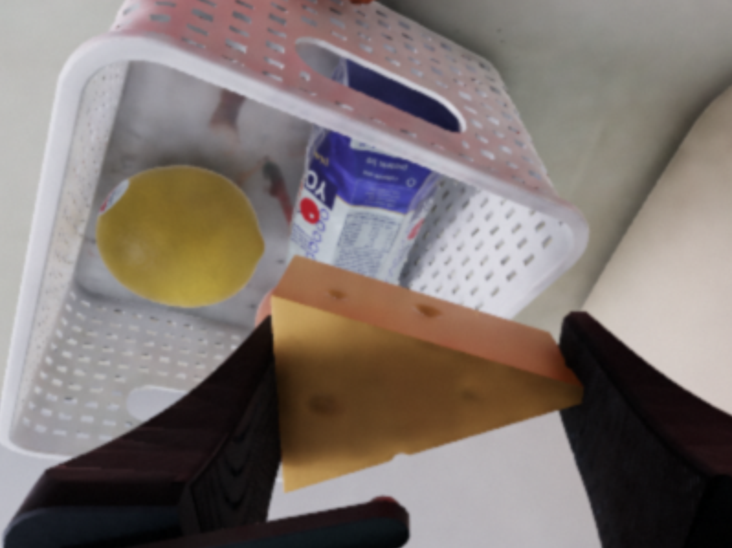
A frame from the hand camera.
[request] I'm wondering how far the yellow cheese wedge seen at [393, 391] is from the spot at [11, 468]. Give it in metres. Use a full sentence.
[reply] The actual distance between the spot at [11, 468] and the yellow cheese wedge seen at [393, 391] is close to 0.335m.
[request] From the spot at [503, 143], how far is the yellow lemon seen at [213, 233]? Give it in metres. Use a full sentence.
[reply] Measured point to point, the spot at [503, 143] and the yellow lemon seen at [213, 233] are 0.110m apart.
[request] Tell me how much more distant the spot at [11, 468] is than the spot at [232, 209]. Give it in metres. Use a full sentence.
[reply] The spot at [11, 468] is more remote from the camera than the spot at [232, 209] by 0.136m.
